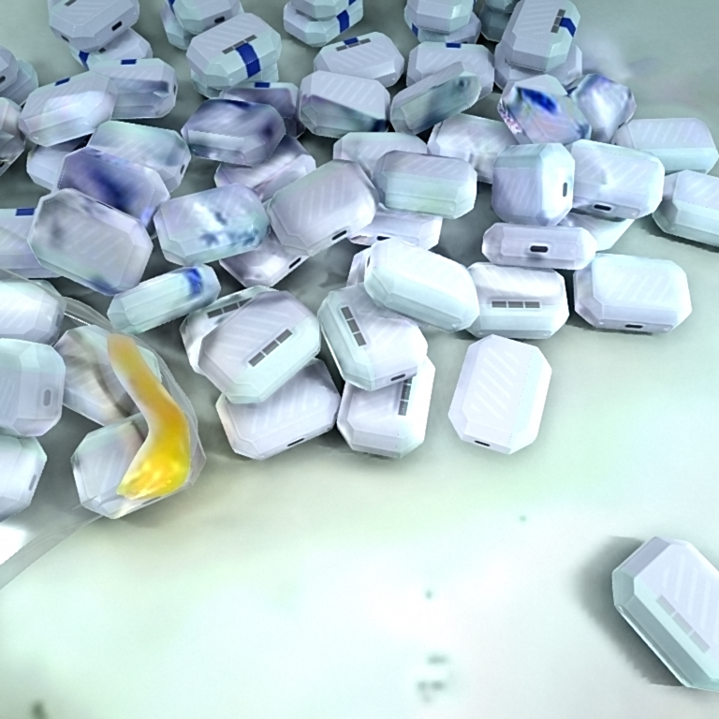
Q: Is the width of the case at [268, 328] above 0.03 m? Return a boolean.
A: true
